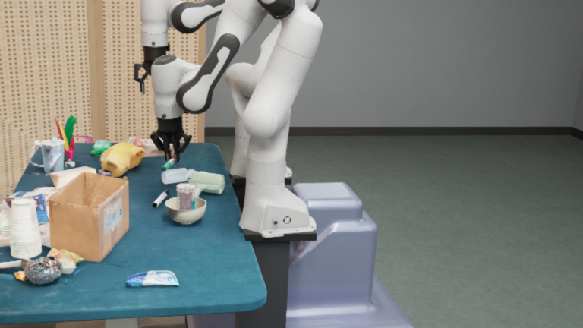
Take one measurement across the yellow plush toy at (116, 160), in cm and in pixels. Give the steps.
True size ≈ 17.7 cm
Endpoints: (98, 172), (139, 146)
Apparent size = √((139 − 98)² + (172 − 146)²) = 49 px
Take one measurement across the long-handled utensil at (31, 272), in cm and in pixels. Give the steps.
True size ≈ 5.4 cm
Endpoints: (31, 260), (32, 283)
Apparent size = √((32 − 31)² + (283 − 260)²) = 23 px
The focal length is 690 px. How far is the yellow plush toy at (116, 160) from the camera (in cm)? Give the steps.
Depth = focal length × true size ÷ apparent size = 690 × 17.7 ÷ 49 = 249.2 cm
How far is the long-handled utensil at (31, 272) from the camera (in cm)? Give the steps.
Depth = focal length × true size ÷ apparent size = 690 × 5.4 ÷ 23 = 162.0 cm
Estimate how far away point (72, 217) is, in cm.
173.0
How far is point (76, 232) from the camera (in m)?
1.747
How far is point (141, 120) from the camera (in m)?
3.257
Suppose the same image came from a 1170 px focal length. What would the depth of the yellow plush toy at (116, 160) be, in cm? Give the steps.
Depth = focal length × true size ÷ apparent size = 1170 × 17.7 ÷ 49 = 422.6 cm
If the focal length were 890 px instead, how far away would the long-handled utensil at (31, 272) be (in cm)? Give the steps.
Depth = focal length × true size ÷ apparent size = 890 × 5.4 ÷ 23 = 209.0 cm
